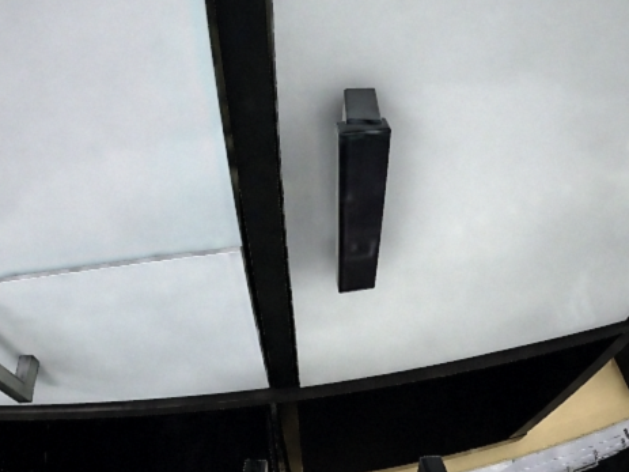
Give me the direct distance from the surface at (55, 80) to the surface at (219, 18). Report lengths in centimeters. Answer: 6.2cm or so.
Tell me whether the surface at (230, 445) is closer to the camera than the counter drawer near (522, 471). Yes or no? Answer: Yes
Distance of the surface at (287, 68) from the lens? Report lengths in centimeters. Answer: Estimated at 14.6cm.
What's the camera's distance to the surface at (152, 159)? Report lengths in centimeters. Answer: About 16.6cm from the camera.
